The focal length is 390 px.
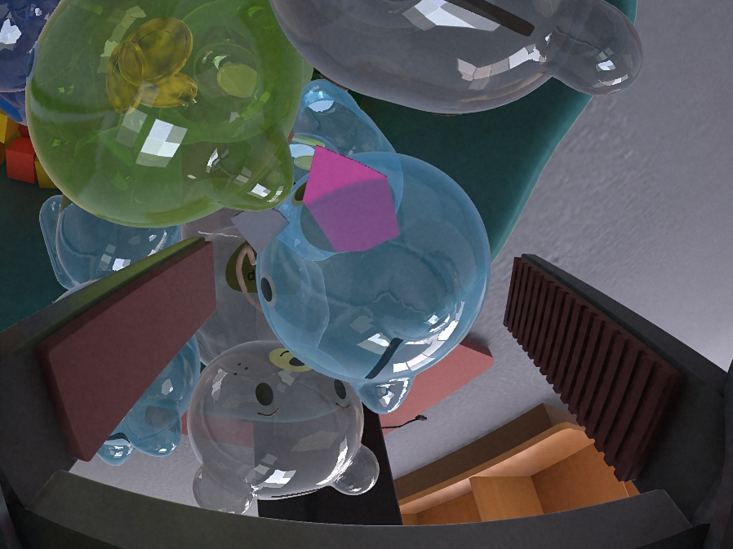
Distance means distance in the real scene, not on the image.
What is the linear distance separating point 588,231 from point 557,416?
68.6cm

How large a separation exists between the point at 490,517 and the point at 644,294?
70.4 cm

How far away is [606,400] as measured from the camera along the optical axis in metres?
0.059

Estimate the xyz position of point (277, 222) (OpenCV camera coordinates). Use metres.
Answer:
(-0.026, -0.015, 0.113)

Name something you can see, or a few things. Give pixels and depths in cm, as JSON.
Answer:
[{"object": "light blue animal bank", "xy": [373, 278], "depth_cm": 10.2}]

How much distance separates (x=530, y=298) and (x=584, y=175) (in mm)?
432

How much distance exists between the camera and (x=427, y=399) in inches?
27.61

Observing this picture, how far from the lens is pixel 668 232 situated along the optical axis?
54.8 cm

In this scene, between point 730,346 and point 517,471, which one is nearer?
point 517,471

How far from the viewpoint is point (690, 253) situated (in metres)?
0.612

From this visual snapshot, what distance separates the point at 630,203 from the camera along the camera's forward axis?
1.588 feet

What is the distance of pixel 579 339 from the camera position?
71 mm

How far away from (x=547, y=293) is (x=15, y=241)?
307 mm

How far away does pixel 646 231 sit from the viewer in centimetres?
53.5

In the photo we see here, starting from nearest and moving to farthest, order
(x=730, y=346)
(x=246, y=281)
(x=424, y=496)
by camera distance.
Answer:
1. (x=246, y=281)
2. (x=424, y=496)
3. (x=730, y=346)

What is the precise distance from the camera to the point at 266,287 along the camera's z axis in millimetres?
117

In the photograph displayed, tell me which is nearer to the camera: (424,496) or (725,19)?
(725,19)

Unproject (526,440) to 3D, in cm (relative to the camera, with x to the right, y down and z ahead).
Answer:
(42.9, 44.7, 93.3)
